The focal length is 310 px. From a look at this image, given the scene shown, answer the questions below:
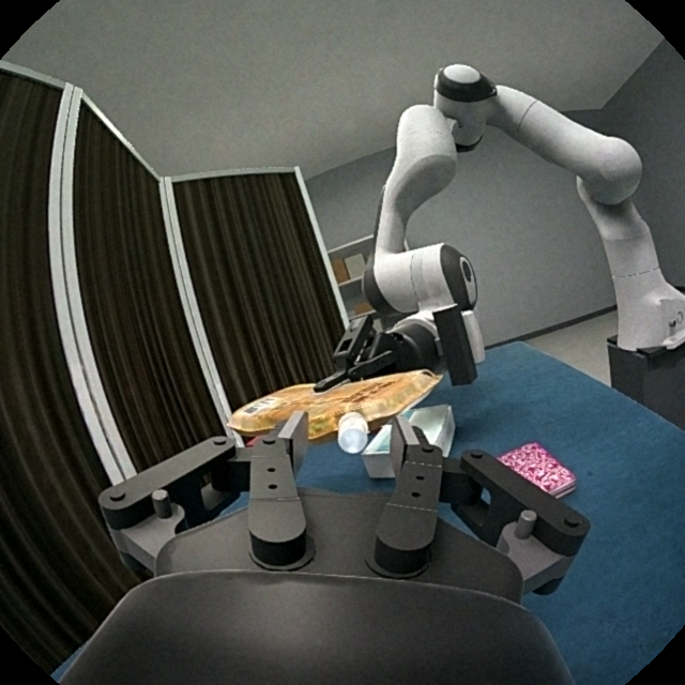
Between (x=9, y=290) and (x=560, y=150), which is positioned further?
(x=560, y=150)

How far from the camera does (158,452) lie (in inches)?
22.43

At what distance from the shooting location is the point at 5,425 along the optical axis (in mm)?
238

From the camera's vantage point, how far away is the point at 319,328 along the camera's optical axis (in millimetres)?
1320

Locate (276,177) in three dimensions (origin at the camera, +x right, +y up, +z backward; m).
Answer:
(-0.311, 0.781, -1.279)

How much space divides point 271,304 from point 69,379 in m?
0.89

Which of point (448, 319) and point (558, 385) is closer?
point (448, 319)

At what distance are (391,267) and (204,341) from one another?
2.748ft

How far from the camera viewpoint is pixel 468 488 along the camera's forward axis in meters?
0.10

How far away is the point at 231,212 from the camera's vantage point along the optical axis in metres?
1.15

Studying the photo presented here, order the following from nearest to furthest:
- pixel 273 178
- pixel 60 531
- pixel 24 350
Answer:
pixel 60 531
pixel 24 350
pixel 273 178

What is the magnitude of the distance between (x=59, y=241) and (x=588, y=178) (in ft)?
3.20

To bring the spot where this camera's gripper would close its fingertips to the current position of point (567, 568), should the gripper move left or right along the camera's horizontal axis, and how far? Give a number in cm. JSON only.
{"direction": "right", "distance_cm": 5.8}

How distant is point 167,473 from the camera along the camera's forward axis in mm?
78

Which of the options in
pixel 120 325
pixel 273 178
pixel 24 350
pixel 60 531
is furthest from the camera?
pixel 273 178

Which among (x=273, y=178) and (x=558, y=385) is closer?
(x=558, y=385)

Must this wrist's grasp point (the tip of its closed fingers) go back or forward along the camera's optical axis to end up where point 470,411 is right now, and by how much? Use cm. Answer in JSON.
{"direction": "forward", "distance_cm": 32.9}

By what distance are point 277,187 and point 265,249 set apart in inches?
13.15

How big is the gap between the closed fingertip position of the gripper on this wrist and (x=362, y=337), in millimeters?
168

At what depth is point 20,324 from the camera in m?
0.30

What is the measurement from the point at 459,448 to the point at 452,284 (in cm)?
22.4

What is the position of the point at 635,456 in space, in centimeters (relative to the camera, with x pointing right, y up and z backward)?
(29.3, -11.4, -19.0)

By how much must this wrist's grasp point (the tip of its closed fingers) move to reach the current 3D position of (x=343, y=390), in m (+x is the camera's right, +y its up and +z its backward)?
(-0.003, 0.007, -0.107)

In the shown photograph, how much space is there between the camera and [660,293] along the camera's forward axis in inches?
13.18

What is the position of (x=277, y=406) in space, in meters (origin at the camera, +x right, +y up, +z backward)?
(-0.059, -0.058, -0.270)

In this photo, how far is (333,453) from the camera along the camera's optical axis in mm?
499

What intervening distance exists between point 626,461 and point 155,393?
34.21 inches
